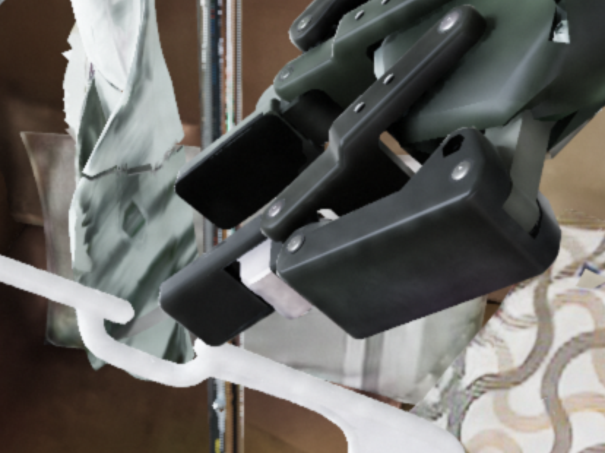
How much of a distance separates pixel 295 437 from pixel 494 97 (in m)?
1.486

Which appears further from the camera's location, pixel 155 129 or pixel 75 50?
pixel 75 50

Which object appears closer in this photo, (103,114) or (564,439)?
(103,114)

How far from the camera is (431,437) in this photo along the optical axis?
43.1 cm

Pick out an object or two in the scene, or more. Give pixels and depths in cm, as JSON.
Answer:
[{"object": "metal clothes stand", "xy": [217, 111], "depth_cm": 80.5}, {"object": "white plastic hanger", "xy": [418, 449], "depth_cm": 43.8}]

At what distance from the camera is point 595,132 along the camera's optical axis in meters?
1.811

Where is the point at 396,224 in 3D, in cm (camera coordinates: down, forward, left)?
(0.0, 27.8, -1.9)

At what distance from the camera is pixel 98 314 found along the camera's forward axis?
391 mm

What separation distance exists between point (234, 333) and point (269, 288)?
0.030 m

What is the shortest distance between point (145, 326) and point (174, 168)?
0.072 meters

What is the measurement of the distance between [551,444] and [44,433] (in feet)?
2.092

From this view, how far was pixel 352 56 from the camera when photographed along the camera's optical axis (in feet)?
1.136

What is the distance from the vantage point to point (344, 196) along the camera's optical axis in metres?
0.314

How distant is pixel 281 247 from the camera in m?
0.318

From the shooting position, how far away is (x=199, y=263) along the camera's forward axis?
33.6cm

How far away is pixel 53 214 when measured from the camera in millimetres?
1837

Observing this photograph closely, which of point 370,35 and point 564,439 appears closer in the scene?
point 370,35

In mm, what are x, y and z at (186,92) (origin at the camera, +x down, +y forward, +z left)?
(-181, 1898, 157)
